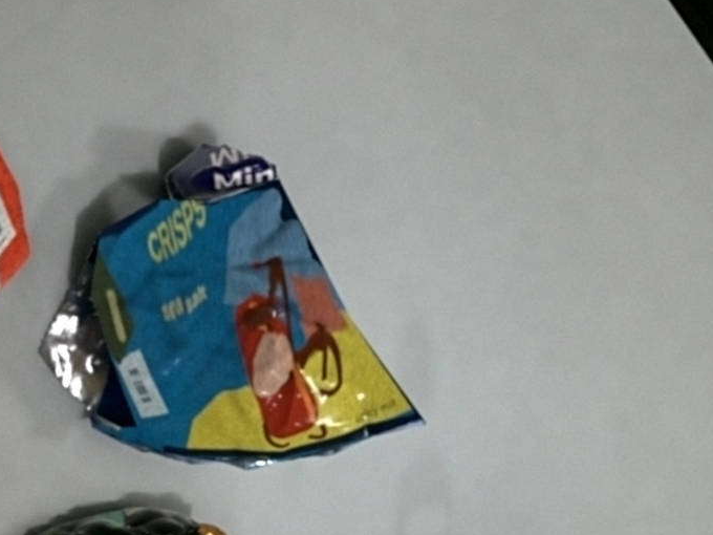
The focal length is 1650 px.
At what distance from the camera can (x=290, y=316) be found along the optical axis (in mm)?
706

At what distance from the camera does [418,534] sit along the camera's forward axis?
3.099 ft

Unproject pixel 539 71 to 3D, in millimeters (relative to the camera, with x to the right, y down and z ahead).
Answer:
(116, -124, 1049)

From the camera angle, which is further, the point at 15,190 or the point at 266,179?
the point at 266,179

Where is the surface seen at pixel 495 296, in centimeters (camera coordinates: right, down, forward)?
(8.5, 1.8, 100.9)

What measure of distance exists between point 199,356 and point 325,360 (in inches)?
2.13

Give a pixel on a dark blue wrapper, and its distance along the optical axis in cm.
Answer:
[187, 179], 74.1 cm

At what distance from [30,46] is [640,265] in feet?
1.917

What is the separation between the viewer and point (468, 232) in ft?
3.225

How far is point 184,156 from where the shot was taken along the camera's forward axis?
779 millimetres

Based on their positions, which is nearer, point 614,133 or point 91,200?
point 91,200

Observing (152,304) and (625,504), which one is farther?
(625,504)

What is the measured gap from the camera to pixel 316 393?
0.700 meters

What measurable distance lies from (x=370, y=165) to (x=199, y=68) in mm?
146

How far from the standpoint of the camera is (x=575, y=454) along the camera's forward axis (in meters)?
1.094

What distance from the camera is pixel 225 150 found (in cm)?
75.6

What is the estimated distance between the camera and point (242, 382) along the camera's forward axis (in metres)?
0.688

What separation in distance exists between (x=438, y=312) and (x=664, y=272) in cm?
29.8
